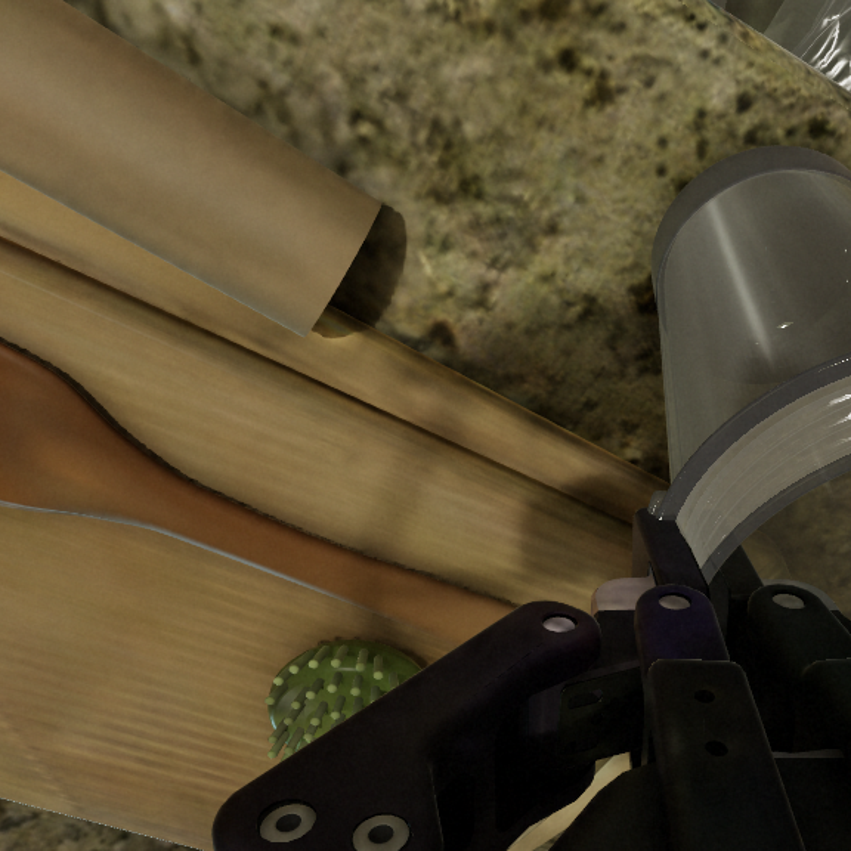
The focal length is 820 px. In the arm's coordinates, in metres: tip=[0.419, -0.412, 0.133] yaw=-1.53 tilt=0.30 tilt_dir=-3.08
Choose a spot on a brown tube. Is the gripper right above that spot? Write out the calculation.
Brown tube: at (209, 192)
Spot straight below the gripper: (615, 278)
Gap right in the image ≈ -0.115 m
Gap up in the image ≈ 0.044 m
Image right, in the arm's axes = (cos(yaw), sin(yaw)) = (cos(-1.53), sin(-1.53)) = (0.041, -0.999)
Image up, in the arm's axes = (-sin(yaw), cos(yaw)) = (0.999, 0.041)
Move = gap right × image right + gap up × image up = -0.115 × (0.041, -0.999) + 0.044 × (0.999, 0.041) = (0.039, 0.117) m
Goal = tip + move = (0.419, -0.412) + (0.039, 0.117) = (0.458, -0.295) m
Distance to move = √(0.039² + 0.117²) = 0.123 m
Lined up (within 0.02 m)? 0.123 ≥ 0.02, so no
